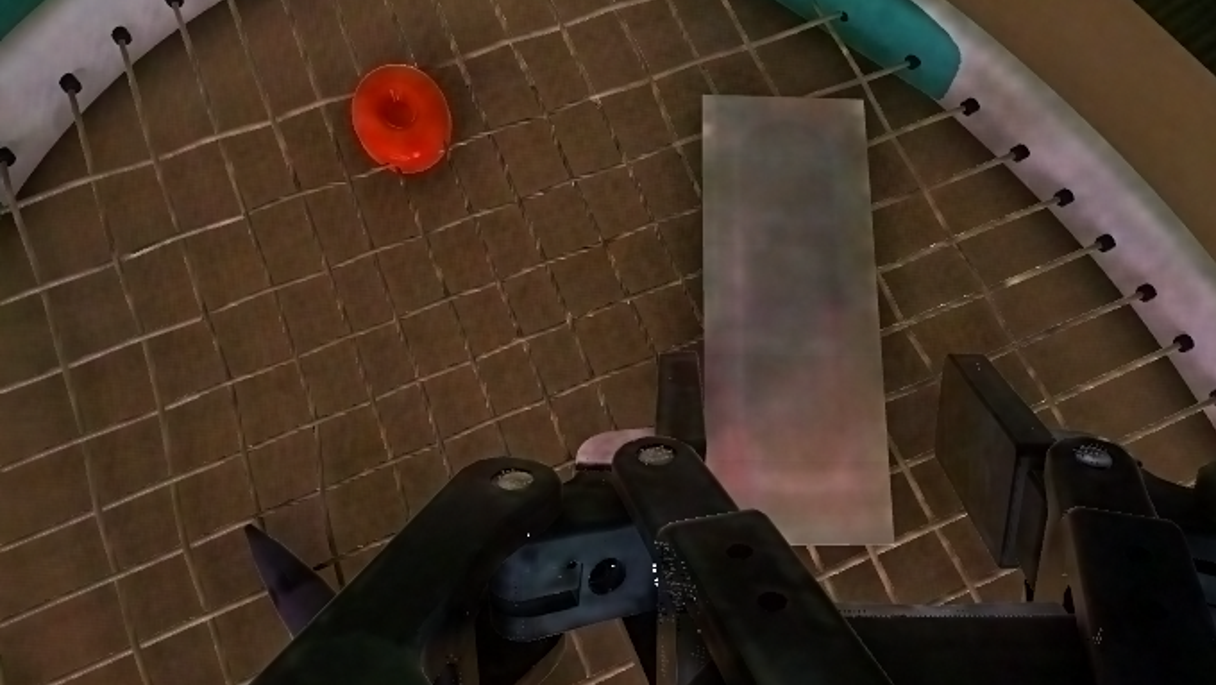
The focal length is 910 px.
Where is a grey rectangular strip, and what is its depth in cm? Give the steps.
Location: (776, 228)
Opposite edges: (773, 96), (803, 545)
Size in the image = sqrt((803 - 773)^2 + (545 - 96)^2) = 450 px
True size ≈ 9.4 cm
Distance from the camera = focal length * true size / size in the image = 910 * 9.4 / 450 = 19.0 cm
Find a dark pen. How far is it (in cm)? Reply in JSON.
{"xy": [274, 560], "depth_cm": 15.4}
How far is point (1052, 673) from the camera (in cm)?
8.8
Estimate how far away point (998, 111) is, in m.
0.195
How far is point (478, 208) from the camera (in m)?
0.201
